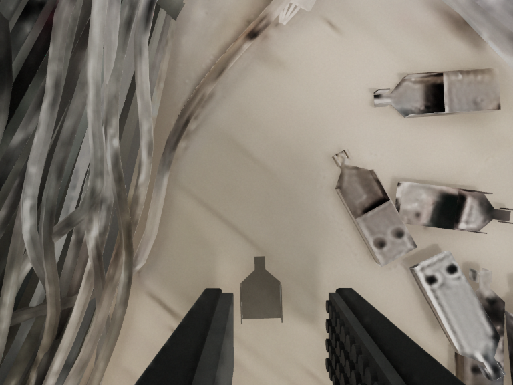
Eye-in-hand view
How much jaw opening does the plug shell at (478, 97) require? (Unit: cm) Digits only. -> 1.3
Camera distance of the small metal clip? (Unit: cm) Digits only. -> 10.8
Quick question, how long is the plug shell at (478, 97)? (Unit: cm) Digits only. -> 3.5
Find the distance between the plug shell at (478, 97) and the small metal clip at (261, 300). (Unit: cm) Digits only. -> 8.7
